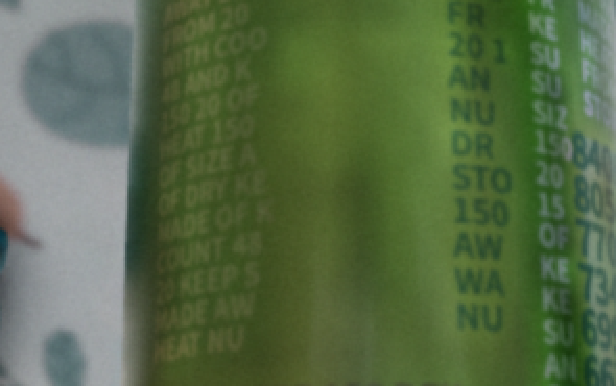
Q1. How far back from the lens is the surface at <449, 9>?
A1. 0.131 metres.

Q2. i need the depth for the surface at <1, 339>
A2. 0.340 metres.

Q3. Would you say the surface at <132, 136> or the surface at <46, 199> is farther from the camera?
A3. The surface at <46, 199>.

